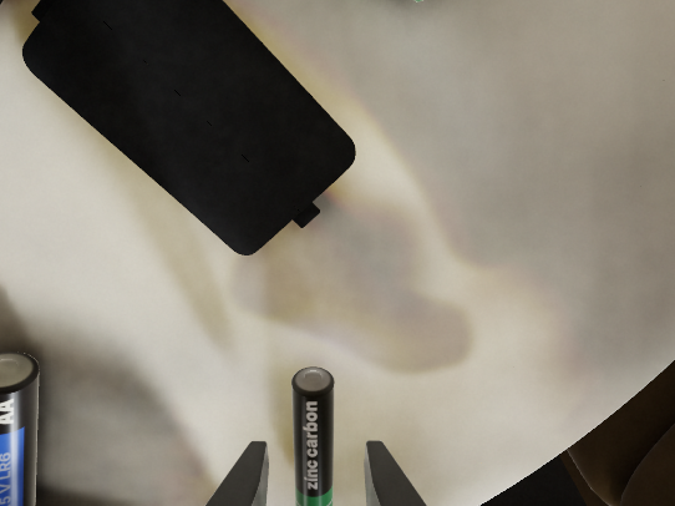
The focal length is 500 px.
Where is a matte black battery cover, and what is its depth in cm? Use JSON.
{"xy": [274, 141], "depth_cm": 9.7}
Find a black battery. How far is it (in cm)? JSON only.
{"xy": [316, 486], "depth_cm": 12.5}
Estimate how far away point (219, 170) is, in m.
0.099
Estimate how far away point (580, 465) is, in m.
0.686
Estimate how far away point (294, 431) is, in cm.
12.1
